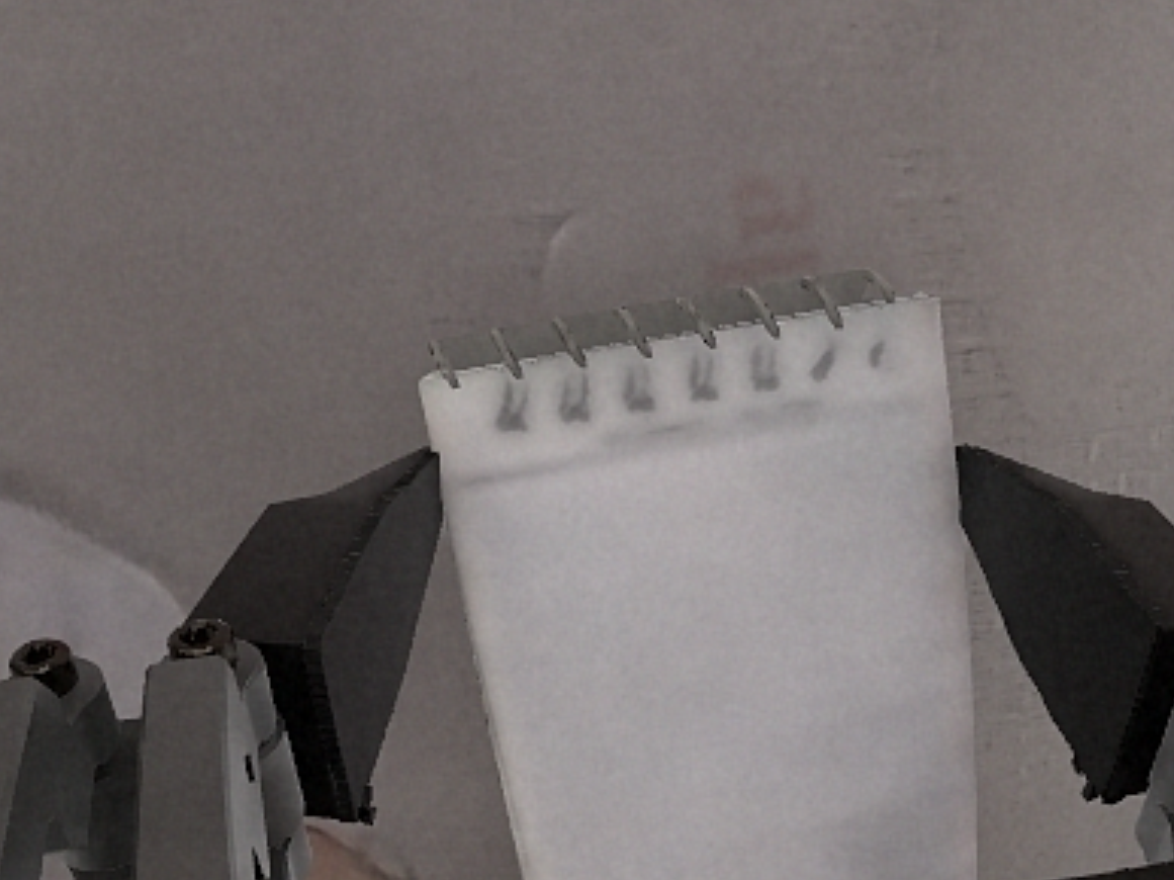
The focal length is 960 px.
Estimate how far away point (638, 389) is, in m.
0.124
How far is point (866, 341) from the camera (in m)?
0.123
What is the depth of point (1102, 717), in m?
0.082
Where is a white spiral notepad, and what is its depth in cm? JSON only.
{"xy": [641, 459], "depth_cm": 12.6}
